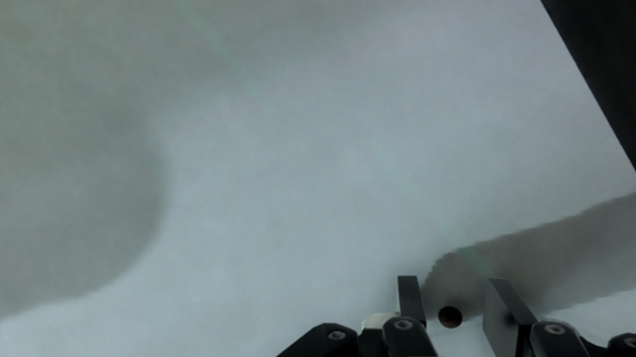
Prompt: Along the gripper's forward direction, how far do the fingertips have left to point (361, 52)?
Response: 0.028 meters

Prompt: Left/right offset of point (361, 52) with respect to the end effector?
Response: left: 0.034 meters

